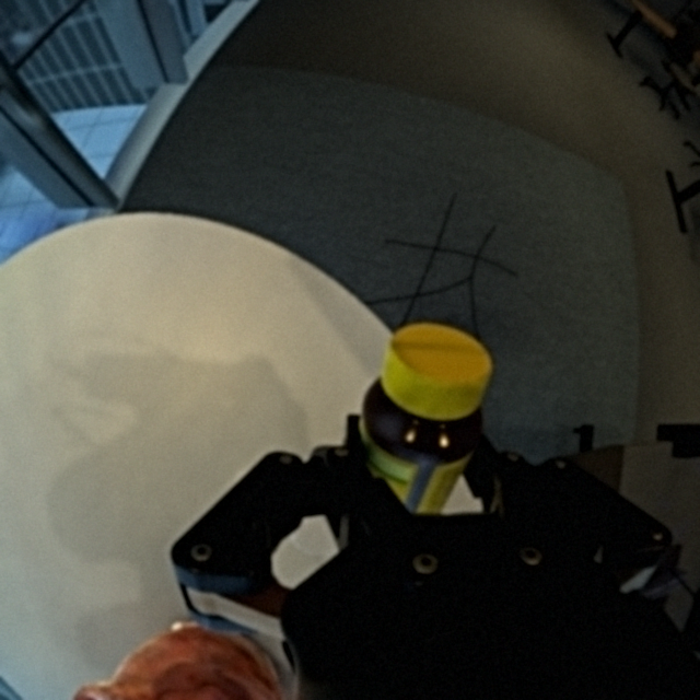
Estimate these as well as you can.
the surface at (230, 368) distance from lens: 34 cm
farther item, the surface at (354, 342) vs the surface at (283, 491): the surface at (354, 342)
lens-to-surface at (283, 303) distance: 35 cm
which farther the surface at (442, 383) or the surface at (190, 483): the surface at (190, 483)
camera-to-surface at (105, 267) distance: 34 cm
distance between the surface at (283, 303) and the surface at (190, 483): 20 cm
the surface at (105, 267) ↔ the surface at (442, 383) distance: 40 cm
